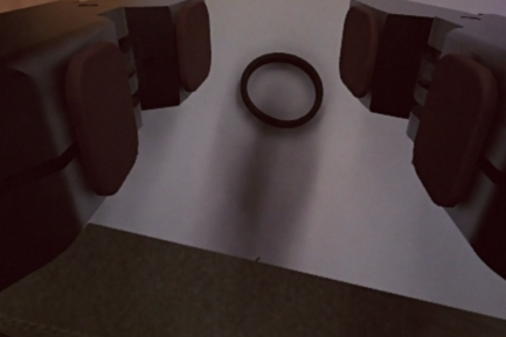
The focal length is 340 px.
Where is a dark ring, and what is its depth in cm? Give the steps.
Pixel: (313, 77)
Edges: (244, 71), (318, 108)
Size in pixels = √((318 - 244)² + (108 - 71)²) = 83 px
Physical size ≈ 4.6 cm
Distance = focal length × physical size / size in pixels = 340 × 4.6 / 83 = 18.8 cm
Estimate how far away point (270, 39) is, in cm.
20.3
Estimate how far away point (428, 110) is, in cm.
7.7
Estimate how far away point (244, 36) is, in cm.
20.3
